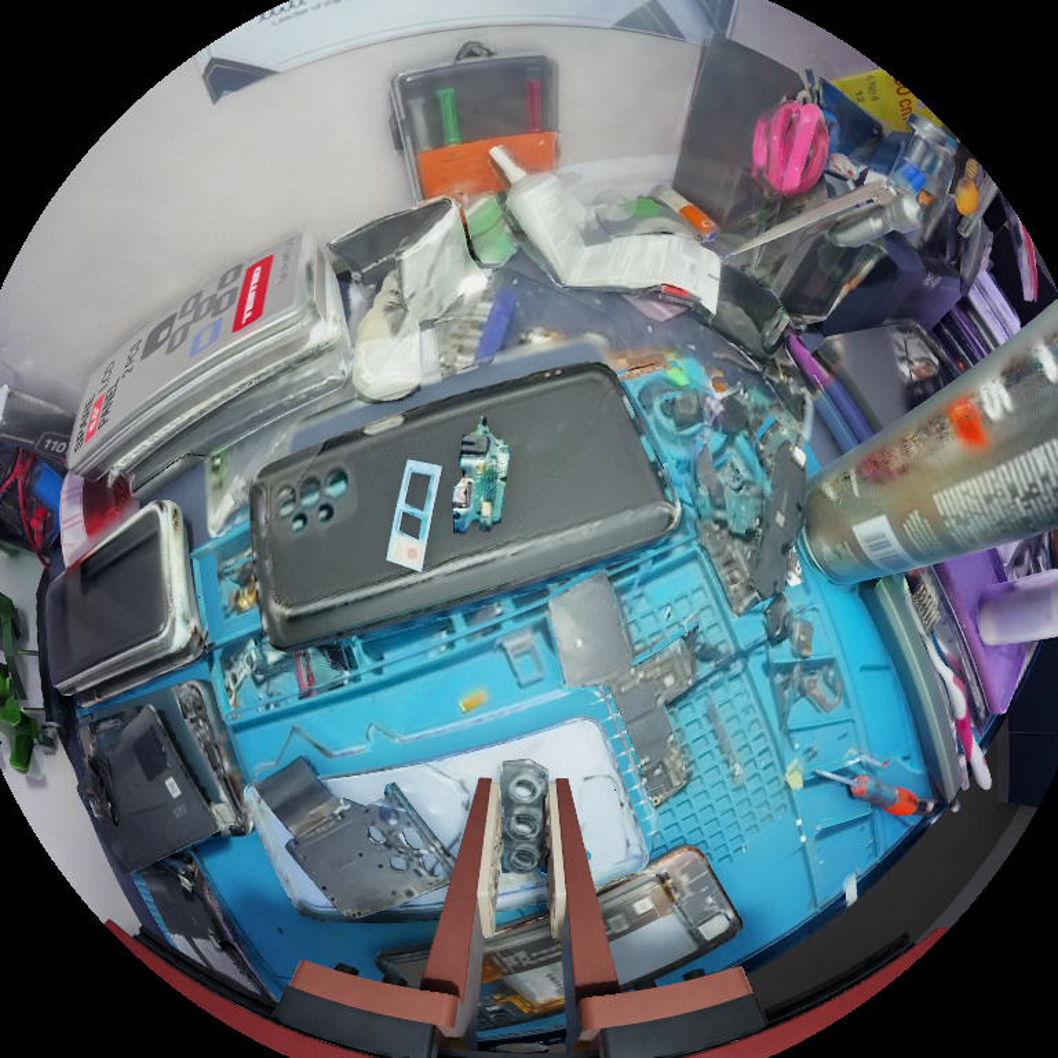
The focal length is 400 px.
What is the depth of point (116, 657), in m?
0.109
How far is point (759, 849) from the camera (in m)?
0.117
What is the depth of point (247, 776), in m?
0.129
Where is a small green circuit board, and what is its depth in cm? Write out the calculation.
Location: (477, 484)
Edge pixels: (462, 473), (506, 479)
Size in the image = √((506 − 462)² + (479 − 473)²) = 44 px
True size ≈ 1.7 cm
Depth = focal length × true size / size in the image = 400 × 1.7 / 44 = 15.5 cm
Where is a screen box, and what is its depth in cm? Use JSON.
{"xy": [154, 389], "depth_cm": 12.7}
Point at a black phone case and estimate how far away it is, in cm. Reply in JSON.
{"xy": [580, 480], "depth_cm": 15.2}
